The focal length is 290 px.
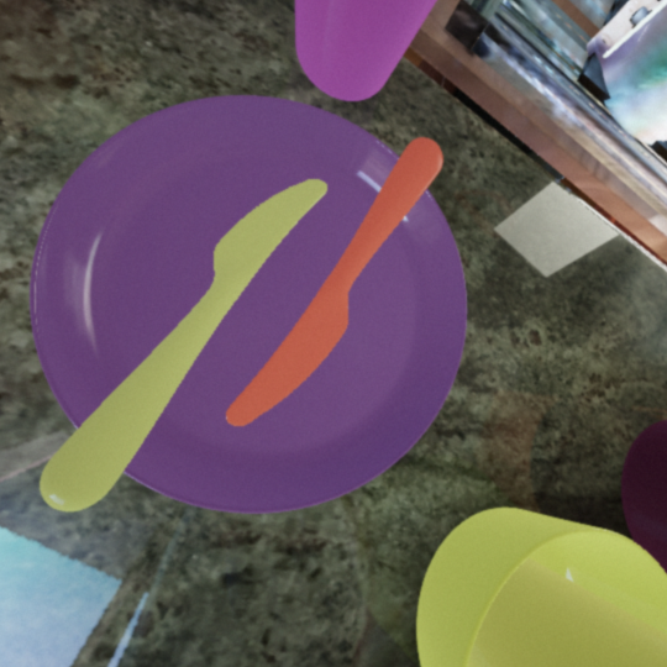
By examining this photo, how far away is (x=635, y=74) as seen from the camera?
28.9 centimetres

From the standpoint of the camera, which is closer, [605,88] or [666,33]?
[666,33]

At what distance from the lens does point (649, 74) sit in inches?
11.05

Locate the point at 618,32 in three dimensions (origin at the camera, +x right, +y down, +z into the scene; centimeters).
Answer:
(38.5, -37.0, 32.0)

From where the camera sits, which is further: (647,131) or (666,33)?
(647,131)

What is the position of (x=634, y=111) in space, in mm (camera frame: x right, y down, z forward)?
(380, -255, 302)

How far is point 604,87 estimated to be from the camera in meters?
0.31

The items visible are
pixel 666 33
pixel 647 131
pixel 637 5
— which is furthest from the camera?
pixel 637 5

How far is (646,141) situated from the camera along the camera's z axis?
1.045 ft

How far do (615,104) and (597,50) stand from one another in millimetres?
71

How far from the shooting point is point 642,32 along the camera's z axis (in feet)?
0.91

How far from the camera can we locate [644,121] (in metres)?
0.30

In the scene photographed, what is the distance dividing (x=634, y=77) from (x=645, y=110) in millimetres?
39

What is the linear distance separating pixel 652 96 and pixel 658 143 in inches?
2.58

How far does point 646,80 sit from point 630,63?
0.03 meters

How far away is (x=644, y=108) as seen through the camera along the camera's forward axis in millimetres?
296

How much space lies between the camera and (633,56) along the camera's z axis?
0.29m
